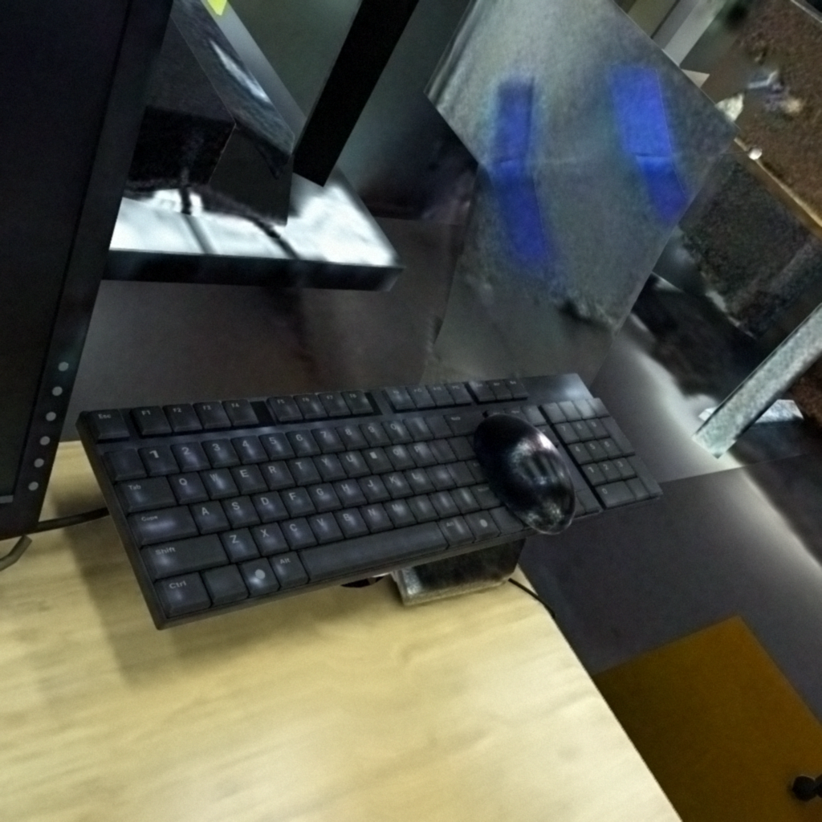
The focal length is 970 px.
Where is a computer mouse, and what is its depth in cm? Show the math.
Position in the image: (547, 482)
Edge pixels: (486, 417), (568, 526)
Span in the image = sqrt((568 - 486)^2 + (526 - 417)^2) = 136 px
Real span: about 9.1 cm
Depth = focal length * real span / span in the image = 970 * 9.1 / 136 = 64.9 cm
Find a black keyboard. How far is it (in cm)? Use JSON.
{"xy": [392, 462], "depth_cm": 60.5}
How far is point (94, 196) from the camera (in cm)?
36.4
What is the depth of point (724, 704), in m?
1.934
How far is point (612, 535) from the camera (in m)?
2.137
